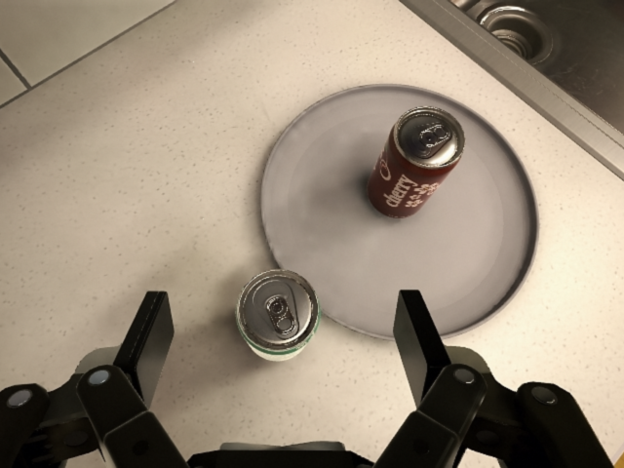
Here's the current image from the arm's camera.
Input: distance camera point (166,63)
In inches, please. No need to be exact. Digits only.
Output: 18
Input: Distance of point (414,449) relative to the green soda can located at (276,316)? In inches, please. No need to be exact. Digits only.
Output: 7
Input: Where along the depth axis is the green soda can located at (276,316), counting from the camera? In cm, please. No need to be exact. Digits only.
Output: 27
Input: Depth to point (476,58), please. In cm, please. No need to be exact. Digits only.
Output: 49
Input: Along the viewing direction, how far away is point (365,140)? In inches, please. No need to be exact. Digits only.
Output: 17
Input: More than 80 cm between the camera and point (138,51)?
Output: no
